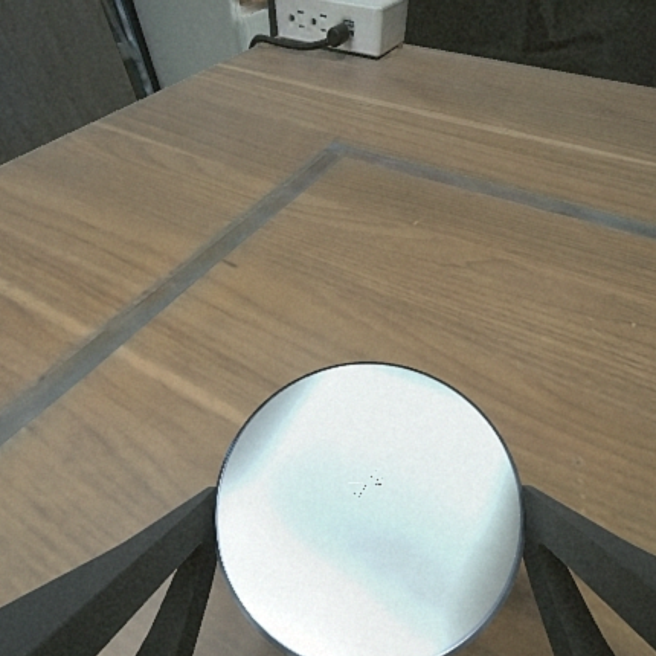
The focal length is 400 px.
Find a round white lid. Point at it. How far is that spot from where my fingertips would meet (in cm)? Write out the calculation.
Where the fingertips would meet: pixel (367, 503), depth: about 11.2 cm
Round white lid: pixel (394, 488), depth: about 10.6 cm
Ahead = object depth - fingertip depth = 10.6 - 11.2 = -0.6 cm
Right of the fingertips: about 0.7 cm
Down from the fingertips: about -0.6 cm
Distance = sqrt(ahead^2 + right^2 + down^2) = sqrt((-0.6)^2 + 0.7^2 + (-0.6)^2) = 1.1 cm
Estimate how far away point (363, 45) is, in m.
0.449
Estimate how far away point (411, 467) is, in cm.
10.9
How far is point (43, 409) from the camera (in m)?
0.184
